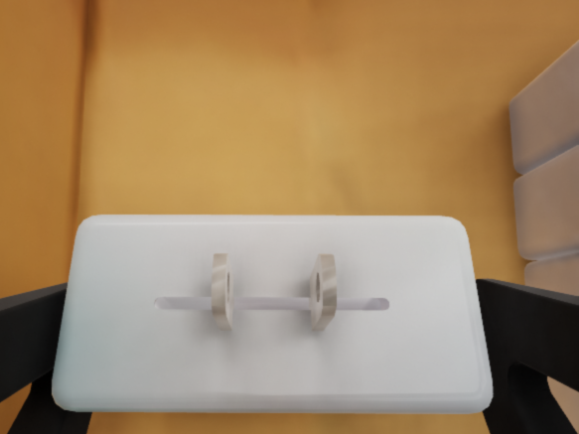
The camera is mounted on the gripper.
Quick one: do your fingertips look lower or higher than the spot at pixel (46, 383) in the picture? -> higher
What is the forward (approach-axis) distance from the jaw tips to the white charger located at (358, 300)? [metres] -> 0.022 metres
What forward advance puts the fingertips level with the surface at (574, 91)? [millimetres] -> 39 millimetres
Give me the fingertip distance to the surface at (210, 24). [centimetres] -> 9.5 centimetres
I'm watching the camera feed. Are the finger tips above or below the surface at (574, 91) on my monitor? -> below
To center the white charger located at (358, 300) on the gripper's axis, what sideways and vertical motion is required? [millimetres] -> 18 millimetres right; 11 millimetres down
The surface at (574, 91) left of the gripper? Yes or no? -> no
